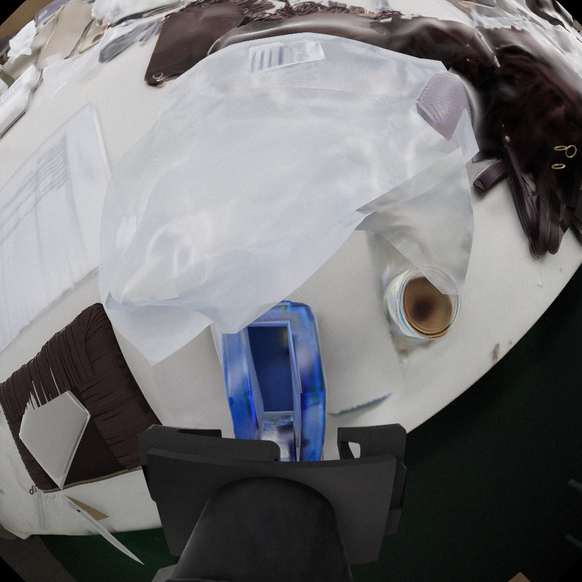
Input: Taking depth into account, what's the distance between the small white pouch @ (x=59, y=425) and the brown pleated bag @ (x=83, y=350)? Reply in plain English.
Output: From the small white pouch @ (x=59, y=425) to the brown pleated bag @ (x=83, y=350) it is 4.2 in.
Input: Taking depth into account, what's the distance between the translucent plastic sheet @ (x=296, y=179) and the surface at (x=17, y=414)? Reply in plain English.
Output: From the translucent plastic sheet @ (x=296, y=179) to the surface at (x=17, y=414) it is 17.2 in.
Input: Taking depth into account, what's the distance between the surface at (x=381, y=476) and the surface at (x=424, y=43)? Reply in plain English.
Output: From the surface at (x=381, y=476) to the surface at (x=424, y=43) it is 16.3 in.
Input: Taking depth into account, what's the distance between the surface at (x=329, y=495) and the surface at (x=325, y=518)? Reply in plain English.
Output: From the surface at (x=329, y=495) to the surface at (x=325, y=518) it is 0.7 in.
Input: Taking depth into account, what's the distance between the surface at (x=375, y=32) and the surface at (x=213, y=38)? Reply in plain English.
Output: From the surface at (x=375, y=32) to the surface at (x=213, y=38) it is 10.0 in.
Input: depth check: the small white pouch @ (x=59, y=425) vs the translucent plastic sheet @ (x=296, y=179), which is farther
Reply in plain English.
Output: Of the small white pouch @ (x=59, y=425) and the translucent plastic sheet @ (x=296, y=179), the more remote from the camera is the small white pouch.
